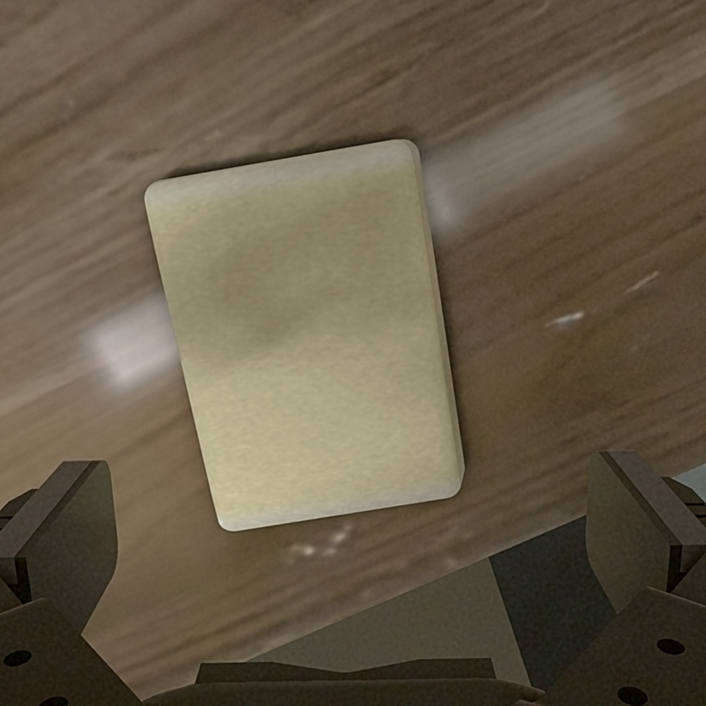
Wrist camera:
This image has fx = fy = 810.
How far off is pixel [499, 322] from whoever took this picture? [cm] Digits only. 24.1
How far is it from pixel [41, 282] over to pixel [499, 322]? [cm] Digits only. 13.5
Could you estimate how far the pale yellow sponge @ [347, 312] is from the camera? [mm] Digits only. 221
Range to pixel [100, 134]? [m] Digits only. 0.227
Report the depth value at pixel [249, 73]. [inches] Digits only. 8.8
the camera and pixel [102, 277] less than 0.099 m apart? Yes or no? no
